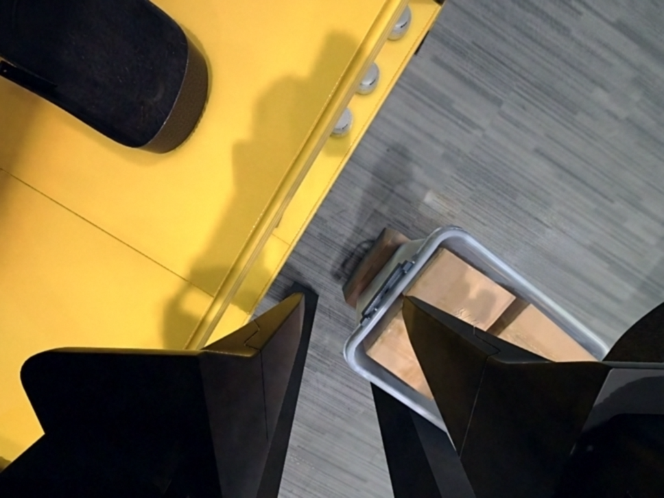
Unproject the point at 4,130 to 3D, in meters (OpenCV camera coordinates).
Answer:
(-0.413, -0.150, 0.279)

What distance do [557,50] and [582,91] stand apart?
0.671ft

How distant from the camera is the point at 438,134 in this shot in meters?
0.984

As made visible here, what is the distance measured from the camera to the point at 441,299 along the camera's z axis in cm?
54.3

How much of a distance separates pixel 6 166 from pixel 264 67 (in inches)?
14.07

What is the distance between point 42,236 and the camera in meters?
0.298

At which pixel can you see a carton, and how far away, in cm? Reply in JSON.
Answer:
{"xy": [380, 251], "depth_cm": 88.9}

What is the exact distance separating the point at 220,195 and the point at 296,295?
0.243 m

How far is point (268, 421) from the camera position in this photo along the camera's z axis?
6.5 centimetres

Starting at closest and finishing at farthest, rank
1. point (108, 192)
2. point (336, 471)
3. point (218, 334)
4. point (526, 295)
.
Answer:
1. point (108, 192)
2. point (526, 295)
3. point (218, 334)
4. point (336, 471)

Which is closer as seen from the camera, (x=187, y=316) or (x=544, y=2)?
(x=187, y=316)

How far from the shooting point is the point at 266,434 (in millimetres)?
65

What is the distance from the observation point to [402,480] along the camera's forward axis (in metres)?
0.564

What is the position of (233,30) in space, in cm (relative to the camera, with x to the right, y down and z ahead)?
(-11.5, -25.5, 25.9)

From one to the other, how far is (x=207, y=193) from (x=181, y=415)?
0.985ft

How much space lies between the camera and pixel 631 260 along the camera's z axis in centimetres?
105.4

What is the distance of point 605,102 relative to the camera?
3.134 feet

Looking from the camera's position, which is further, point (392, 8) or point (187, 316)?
point (187, 316)
